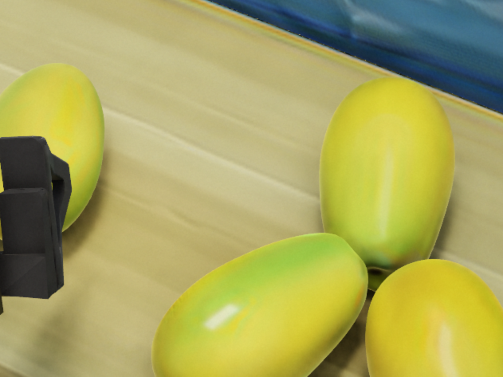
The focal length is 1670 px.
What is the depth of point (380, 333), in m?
0.75
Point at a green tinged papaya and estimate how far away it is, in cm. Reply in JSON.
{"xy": [307, 283], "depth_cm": 76.0}
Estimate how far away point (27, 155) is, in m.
0.69
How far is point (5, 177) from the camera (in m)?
0.69
